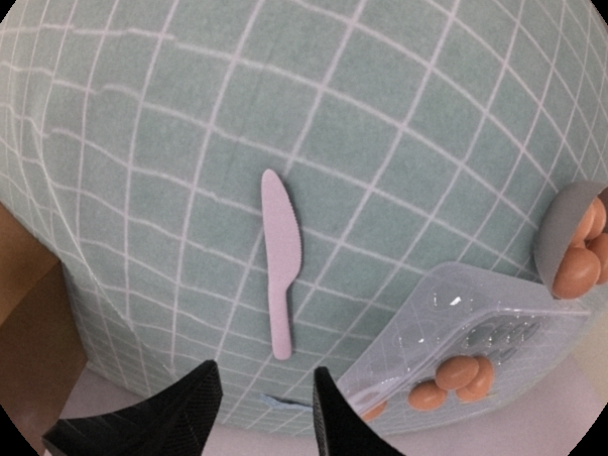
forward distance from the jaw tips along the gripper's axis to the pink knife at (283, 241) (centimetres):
6.2
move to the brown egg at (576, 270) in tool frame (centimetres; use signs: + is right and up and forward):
[22.3, 2.7, 1.7]
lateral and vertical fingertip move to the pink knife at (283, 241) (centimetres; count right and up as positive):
[0.4, 5.2]
